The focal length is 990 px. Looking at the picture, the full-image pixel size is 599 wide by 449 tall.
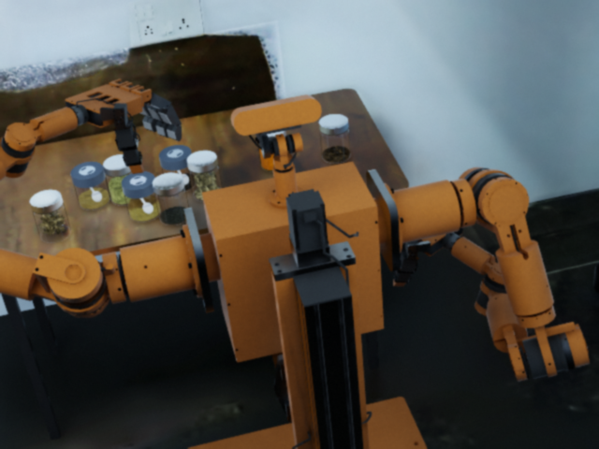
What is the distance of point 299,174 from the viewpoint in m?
1.885

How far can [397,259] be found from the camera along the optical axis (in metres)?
1.864

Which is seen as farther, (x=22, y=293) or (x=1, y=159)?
(x=1, y=159)

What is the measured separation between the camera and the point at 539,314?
1943 millimetres

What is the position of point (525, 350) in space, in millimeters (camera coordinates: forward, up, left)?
(1933, -245, -439)

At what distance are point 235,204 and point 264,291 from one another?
6.63 inches

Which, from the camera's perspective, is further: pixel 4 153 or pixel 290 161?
pixel 4 153

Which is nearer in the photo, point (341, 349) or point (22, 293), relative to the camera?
point (341, 349)

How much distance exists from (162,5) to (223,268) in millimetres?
1464

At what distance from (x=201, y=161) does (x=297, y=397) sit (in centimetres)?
97.7

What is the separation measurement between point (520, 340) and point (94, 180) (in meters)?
1.229

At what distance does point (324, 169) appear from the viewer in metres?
1.891

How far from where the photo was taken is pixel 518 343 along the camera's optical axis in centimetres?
200.1

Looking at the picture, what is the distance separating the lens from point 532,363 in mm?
1923

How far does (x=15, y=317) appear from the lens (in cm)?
272.4

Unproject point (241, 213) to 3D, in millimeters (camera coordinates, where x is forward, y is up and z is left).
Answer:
(1796, 19, 106)

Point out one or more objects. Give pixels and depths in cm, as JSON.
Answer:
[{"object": "silver lid jar", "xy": [51, 229], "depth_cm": 255.8}]

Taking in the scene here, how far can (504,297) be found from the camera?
6.957 ft
